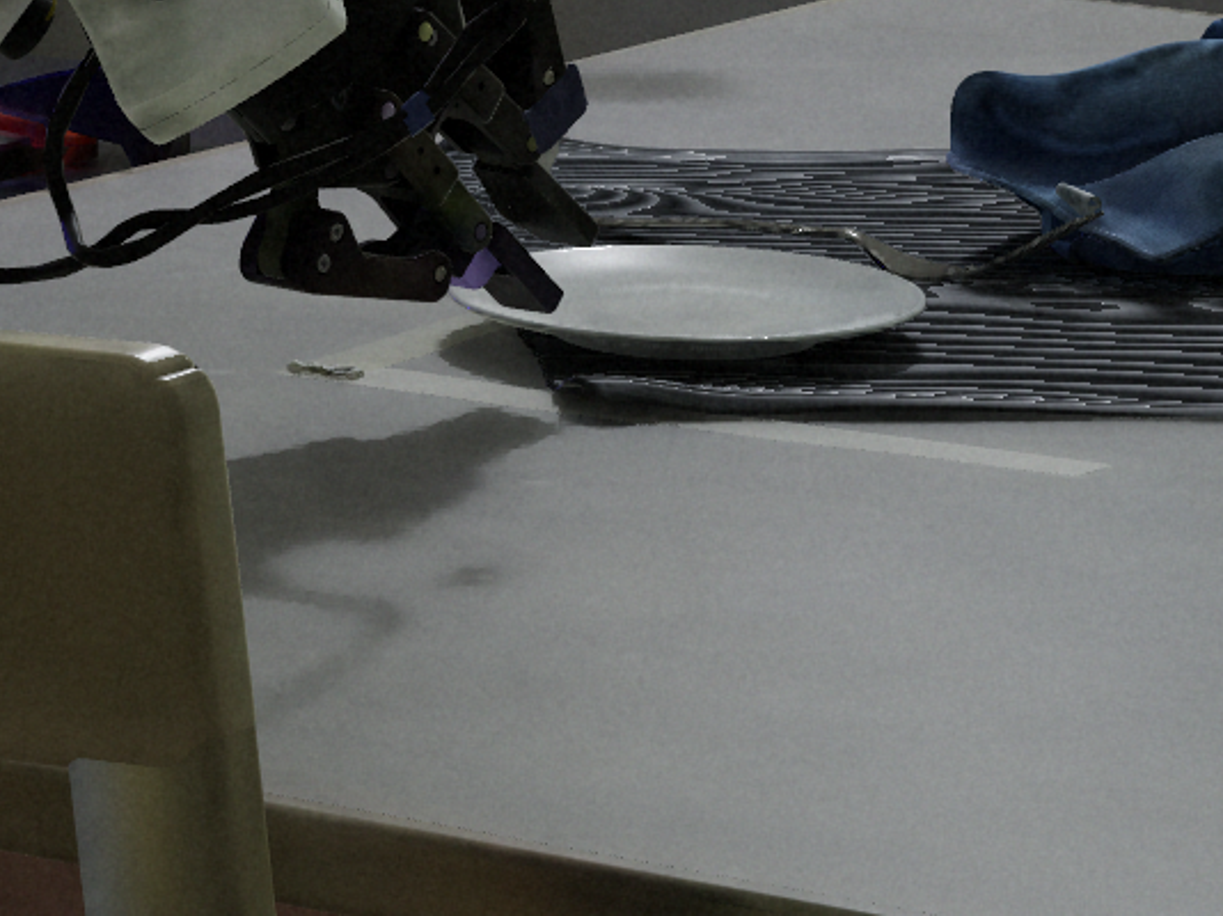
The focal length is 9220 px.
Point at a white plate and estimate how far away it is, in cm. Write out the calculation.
Pixel: (635, 285)
Endpoints: (458, 302), (925, 302)
Apparent size = 925 - 458 = 467 px
True size ≈ 13.7 cm
Distance = focal length * true size / apparent size = 9220 * 13.7 / 467 = 270.5 cm
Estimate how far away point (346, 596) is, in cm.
236.4
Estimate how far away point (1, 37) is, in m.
2.545
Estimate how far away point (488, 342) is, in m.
2.699
